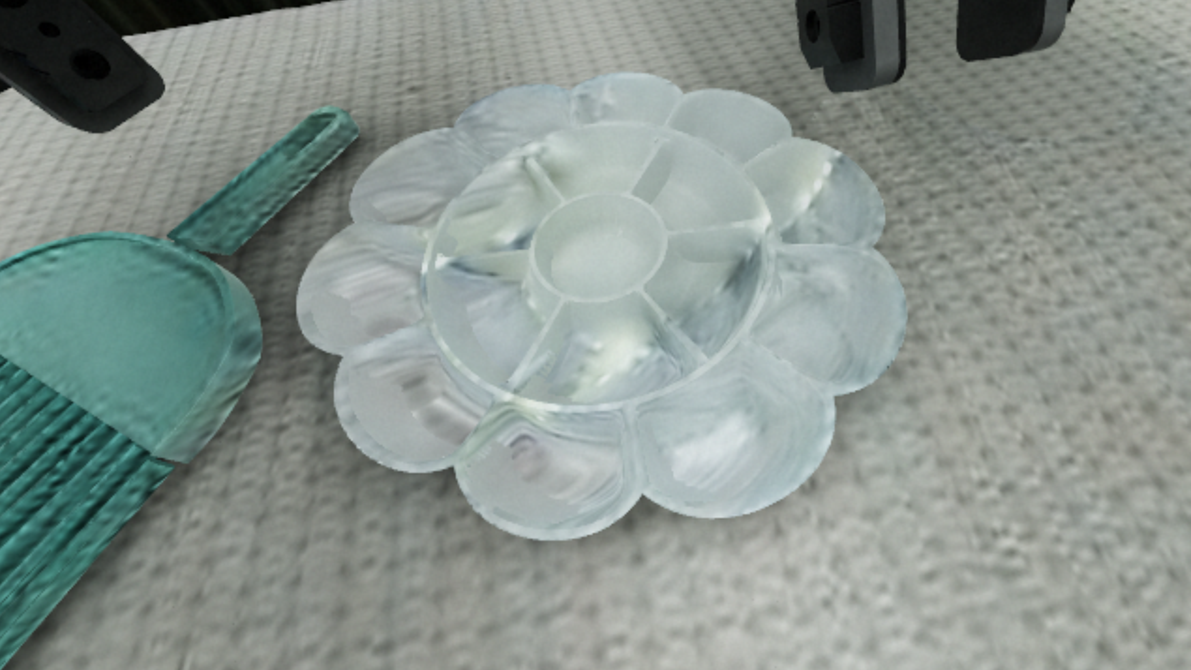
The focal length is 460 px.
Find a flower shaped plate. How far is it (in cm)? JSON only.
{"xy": [586, 216], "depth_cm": 15.6}
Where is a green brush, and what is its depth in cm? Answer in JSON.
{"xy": [117, 336], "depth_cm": 14.1}
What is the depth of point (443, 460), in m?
0.10
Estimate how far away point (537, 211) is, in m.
0.17
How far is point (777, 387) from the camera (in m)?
0.12
